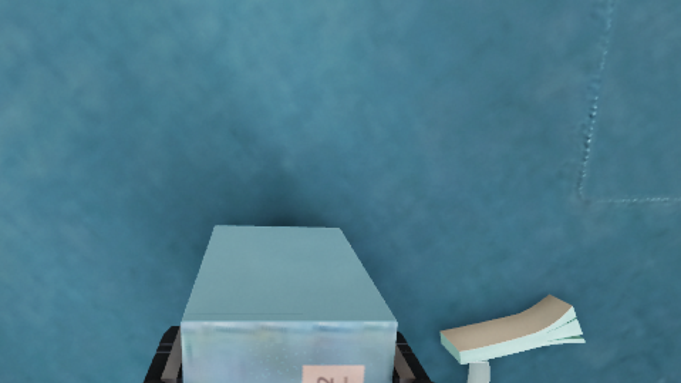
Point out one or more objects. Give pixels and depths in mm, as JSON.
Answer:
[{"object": "flared strip", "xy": [549, 318], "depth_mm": 256}]

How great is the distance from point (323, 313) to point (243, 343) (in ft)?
0.090

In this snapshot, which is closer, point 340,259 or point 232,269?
point 232,269

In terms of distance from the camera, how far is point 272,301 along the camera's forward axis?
113 millimetres

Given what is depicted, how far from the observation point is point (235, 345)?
101mm

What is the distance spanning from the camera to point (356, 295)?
0.124 meters

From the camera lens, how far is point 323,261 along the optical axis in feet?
0.484

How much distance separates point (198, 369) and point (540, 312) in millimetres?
234

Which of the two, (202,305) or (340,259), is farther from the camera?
(340,259)

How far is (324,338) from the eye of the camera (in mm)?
108

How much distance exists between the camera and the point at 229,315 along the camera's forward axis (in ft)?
0.332

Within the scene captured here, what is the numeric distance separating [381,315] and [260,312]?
39 millimetres

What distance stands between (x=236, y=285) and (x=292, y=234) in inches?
2.24

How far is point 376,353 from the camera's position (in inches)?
4.49

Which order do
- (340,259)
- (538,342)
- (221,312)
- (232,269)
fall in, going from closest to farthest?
1. (221,312)
2. (232,269)
3. (340,259)
4. (538,342)

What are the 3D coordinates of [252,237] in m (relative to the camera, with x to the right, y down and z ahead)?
(-0.051, 0.027, 0.163)

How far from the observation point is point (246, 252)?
0.145 m

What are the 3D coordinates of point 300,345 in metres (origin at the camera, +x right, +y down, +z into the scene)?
(-0.017, 0.051, 0.107)
